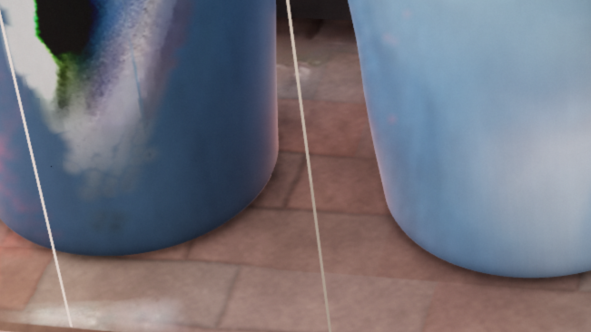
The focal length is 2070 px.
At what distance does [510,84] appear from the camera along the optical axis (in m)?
2.116

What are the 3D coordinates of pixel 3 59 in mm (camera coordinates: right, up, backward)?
(-315, 115, -2228)

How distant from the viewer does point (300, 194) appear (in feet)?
8.099

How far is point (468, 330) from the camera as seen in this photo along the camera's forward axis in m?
2.247

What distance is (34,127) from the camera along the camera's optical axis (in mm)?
2286

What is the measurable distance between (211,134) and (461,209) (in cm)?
29.9

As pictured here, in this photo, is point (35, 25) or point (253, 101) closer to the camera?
point (35, 25)

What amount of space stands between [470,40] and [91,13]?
15.79 inches

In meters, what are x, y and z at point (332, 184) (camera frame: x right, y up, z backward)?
(0.045, -0.022, -2.477)

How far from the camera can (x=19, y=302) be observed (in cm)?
236.4

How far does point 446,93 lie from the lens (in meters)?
2.155

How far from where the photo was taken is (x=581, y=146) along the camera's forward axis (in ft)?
7.132

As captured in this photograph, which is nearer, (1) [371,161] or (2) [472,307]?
(2) [472,307]

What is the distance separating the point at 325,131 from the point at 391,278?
0.979 ft

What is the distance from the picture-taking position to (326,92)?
2629 mm

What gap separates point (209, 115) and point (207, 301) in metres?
0.210

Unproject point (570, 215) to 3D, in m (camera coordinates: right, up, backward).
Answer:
(0.297, -0.053, -2.234)

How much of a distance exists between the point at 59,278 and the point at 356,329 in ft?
1.088

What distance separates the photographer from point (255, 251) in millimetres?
2392

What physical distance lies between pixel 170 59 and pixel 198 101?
0.253 ft
